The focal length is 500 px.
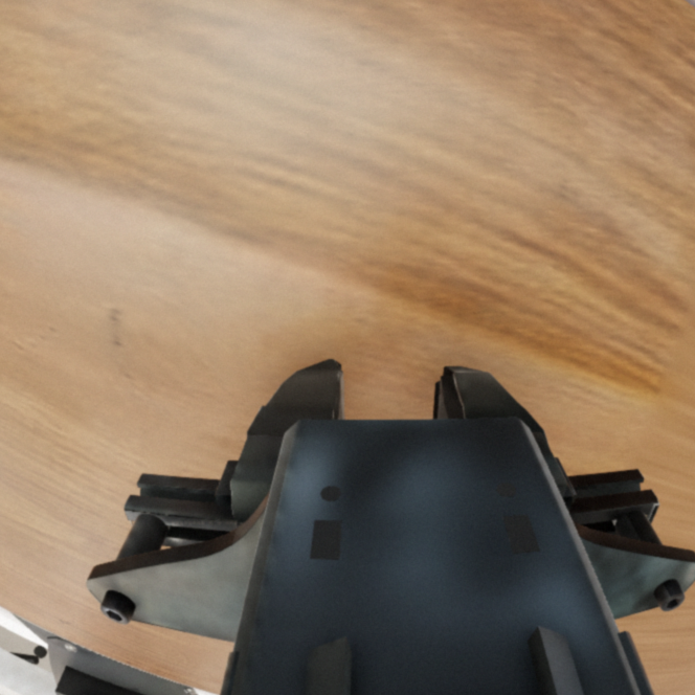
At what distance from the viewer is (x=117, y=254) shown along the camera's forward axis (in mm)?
137

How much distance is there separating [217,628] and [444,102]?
0.420 ft

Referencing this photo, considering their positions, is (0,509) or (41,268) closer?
(41,268)

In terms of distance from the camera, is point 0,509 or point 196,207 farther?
point 0,509

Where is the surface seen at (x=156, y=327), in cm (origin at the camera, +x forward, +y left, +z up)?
(14.6, 5.9, 0.6)

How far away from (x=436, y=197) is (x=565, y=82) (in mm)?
50

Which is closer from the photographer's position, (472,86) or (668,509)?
(472,86)

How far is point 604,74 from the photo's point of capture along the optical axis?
11.0cm

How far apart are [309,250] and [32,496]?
0.16 meters

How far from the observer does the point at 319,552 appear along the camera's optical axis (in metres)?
0.04

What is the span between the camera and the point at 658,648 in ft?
0.74

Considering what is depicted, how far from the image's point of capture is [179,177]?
0.417 ft

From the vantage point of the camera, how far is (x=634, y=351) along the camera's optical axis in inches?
5.68

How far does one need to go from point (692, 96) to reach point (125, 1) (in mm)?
169

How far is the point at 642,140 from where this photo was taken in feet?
0.39

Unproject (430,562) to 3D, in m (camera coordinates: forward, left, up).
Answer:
(0.035, -0.006, -0.017)

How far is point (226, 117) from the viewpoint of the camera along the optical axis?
12.0 cm

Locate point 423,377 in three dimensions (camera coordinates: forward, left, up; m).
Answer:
(0.150, -0.023, -0.009)

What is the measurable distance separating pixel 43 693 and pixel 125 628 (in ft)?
0.96

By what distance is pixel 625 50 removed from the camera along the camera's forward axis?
0.11 metres

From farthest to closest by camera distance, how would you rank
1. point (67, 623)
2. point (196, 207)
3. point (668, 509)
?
point (67, 623) > point (668, 509) > point (196, 207)

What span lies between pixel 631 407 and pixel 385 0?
0.15 metres

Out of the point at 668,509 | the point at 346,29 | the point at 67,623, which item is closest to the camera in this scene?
the point at 346,29
